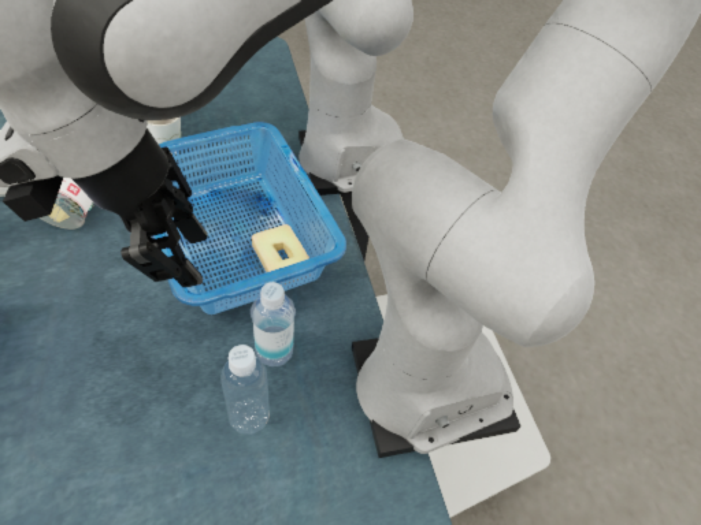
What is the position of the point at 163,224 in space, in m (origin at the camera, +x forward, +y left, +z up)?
(0.513, 0.171, 0.034)

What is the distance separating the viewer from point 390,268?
565 millimetres

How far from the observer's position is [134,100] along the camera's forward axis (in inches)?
12.71

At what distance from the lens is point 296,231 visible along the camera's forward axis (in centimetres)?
97.3

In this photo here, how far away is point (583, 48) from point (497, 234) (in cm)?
16.3

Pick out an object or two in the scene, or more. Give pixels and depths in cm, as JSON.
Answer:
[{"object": "labelled water bottle", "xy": [271, 349], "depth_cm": 77.5}, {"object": "blue plastic basket", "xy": [260, 133], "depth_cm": 101.1}, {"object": "clear plastic bottle", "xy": [251, 393], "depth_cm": 65.7}]

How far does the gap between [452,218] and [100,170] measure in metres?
0.291

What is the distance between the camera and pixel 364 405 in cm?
77.1

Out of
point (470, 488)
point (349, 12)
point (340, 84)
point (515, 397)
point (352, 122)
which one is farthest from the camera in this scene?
point (515, 397)

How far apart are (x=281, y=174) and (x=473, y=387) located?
0.502 metres

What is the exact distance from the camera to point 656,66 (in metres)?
0.457

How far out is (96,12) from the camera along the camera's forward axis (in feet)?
0.952

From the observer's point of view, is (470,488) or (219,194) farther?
(470,488)

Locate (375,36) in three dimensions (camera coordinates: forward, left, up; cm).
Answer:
(77.1, -3.5, 31.2)

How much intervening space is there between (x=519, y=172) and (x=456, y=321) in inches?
7.53

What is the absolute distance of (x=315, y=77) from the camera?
3.035 ft

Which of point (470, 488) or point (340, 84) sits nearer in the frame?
point (340, 84)

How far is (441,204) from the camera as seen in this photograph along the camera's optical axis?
50.0 centimetres
